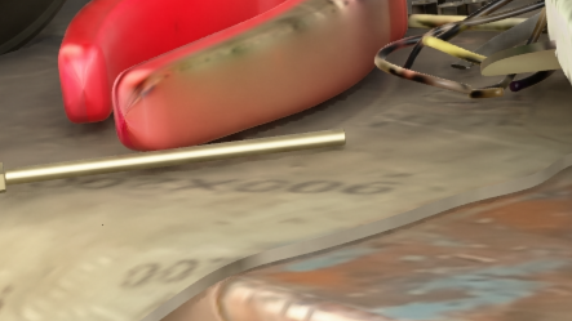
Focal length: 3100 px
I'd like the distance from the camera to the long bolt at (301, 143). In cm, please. About 63.9 cm
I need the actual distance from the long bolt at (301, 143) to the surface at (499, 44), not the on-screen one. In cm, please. About 7.7 cm
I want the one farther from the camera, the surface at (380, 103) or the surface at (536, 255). The surface at (380, 103)
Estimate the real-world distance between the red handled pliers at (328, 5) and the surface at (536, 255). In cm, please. About 13.3 cm
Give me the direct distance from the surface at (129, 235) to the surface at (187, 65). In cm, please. About 5.7 cm
